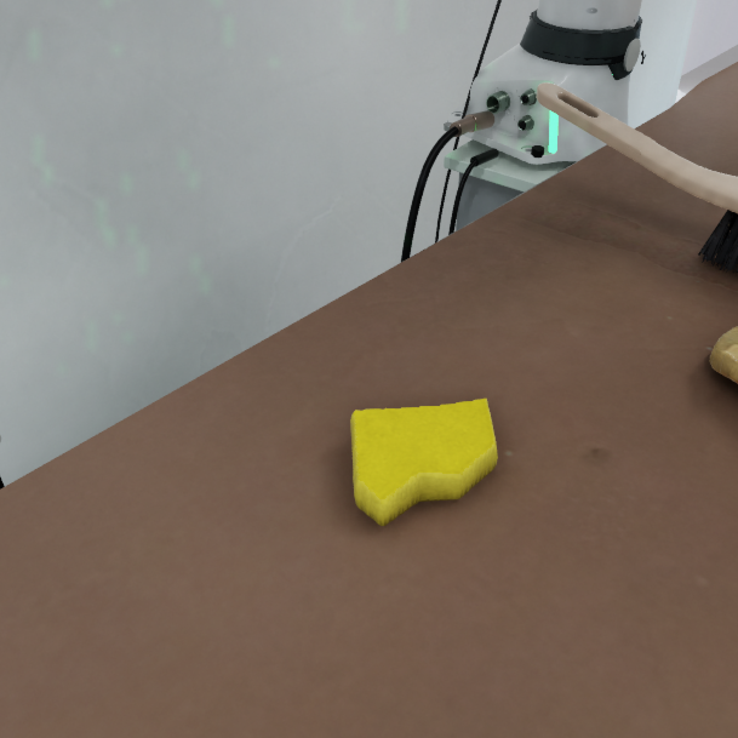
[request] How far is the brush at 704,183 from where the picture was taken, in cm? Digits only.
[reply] 49.3
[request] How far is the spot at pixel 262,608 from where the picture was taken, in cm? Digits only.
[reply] 31.8
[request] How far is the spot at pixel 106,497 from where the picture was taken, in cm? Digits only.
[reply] 36.8
